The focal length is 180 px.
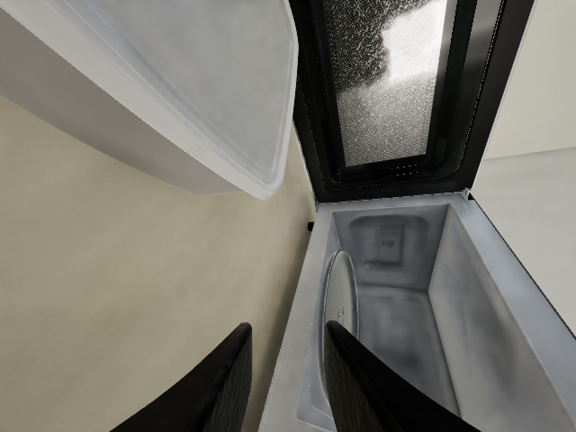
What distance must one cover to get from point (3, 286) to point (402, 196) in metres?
0.382

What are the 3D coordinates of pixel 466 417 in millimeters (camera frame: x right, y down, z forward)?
(257, 289, 261)

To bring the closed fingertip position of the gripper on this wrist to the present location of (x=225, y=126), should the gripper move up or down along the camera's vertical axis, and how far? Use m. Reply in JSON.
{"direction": "up", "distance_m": 0.097}

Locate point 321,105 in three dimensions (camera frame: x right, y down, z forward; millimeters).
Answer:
(47, -154, 253)

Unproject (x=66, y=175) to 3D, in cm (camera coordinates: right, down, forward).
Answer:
(-9.8, -1.8, 8.0)

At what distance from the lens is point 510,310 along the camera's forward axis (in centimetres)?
16.1

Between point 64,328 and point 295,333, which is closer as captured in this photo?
point 64,328

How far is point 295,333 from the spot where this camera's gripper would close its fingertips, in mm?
147

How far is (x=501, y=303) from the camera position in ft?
0.560

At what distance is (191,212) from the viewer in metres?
0.135

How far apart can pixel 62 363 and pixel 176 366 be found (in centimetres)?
6.1

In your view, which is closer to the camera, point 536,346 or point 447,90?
point 536,346

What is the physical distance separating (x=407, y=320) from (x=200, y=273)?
0.452 metres

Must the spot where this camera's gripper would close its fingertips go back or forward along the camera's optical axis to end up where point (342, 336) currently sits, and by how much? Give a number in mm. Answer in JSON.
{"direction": "back", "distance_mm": 16}

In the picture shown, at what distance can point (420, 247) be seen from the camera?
0.342 meters

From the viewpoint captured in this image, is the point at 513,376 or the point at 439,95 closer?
the point at 513,376

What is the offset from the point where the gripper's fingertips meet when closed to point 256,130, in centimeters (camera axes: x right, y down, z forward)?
(-1.9, -10.5, 2.9)

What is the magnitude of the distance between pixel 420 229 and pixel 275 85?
326 millimetres

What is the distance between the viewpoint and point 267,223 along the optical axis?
233 mm

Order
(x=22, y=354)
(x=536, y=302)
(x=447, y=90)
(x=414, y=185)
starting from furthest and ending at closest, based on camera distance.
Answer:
1. (x=414, y=185)
2. (x=447, y=90)
3. (x=536, y=302)
4. (x=22, y=354)

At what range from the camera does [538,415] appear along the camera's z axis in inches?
5.41

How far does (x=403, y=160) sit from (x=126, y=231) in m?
0.330

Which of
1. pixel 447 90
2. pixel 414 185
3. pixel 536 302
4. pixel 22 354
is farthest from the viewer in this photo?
pixel 414 185

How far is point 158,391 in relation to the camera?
109 mm

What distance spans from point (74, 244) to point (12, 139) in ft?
0.146

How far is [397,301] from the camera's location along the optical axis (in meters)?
0.426

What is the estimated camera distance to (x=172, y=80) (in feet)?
0.204
